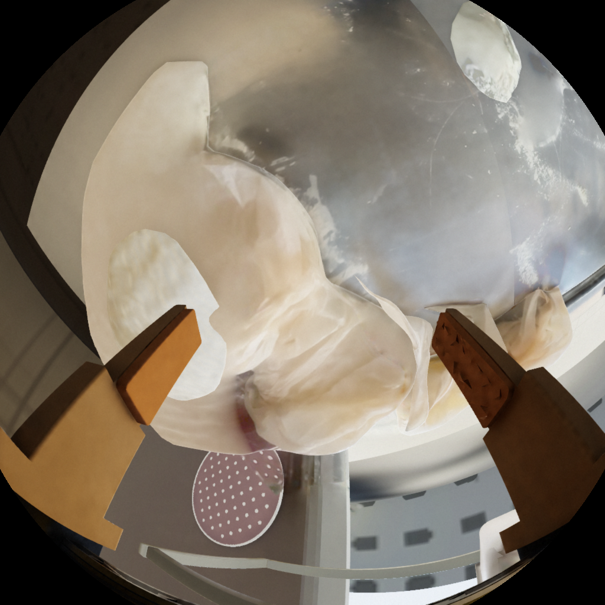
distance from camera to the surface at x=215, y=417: 31 centimetres
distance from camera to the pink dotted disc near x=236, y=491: 43 centimetres
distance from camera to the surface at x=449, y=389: 31 centimetres
